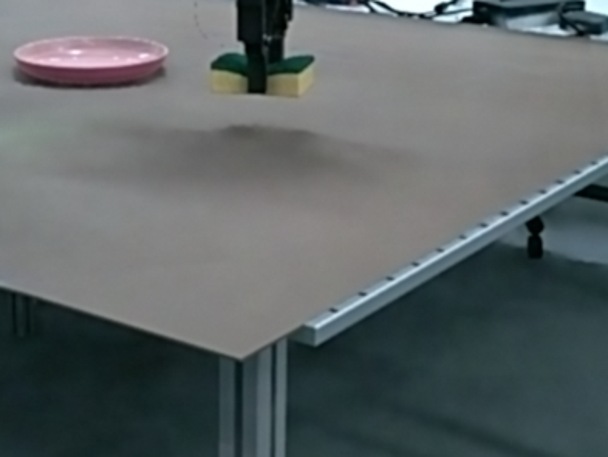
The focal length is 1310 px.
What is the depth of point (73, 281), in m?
0.995
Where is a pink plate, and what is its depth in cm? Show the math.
Position in the image: (99, 51)
Opposite edges: (17, 60), (163, 60)
Apparent span = 163 − 17 = 146 px
Actual span ≈ 18.6 cm
Depth = focal length × actual span ÷ apparent span = 1310 × 18.6 ÷ 146 = 166.9 cm
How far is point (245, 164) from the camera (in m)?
1.292
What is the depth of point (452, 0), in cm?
224.2
